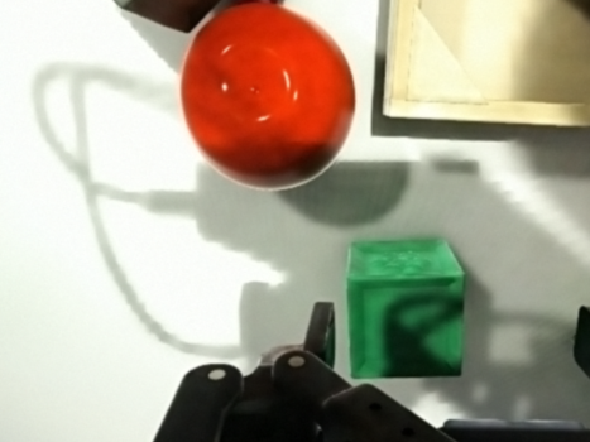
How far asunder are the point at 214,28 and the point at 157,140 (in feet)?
0.322

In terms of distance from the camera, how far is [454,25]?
0.212m

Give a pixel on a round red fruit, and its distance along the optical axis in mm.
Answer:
[283, 100], 166 mm

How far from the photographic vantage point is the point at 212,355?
11.18 inches

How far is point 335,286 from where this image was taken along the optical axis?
26.1 cm

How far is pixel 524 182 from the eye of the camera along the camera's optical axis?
0.231 meters

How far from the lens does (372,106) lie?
233 mm

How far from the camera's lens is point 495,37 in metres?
0.210

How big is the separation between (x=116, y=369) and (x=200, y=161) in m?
0.146

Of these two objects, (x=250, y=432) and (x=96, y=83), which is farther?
(x=96, y=83)

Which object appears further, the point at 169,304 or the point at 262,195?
the point at 169,304

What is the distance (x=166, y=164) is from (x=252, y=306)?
95 mm

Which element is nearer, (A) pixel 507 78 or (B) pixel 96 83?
(A) pixel 507 78

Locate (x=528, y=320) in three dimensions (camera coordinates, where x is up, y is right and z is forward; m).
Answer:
(-0.059, 0.140, 0.250)

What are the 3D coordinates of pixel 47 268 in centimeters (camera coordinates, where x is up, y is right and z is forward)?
(-2.8, -14.4, 28.3)

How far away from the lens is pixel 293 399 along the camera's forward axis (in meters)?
0.103

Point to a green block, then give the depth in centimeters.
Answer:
(384, 339), 21.0 centimeters

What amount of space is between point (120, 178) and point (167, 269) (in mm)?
58

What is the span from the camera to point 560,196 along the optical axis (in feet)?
0.753
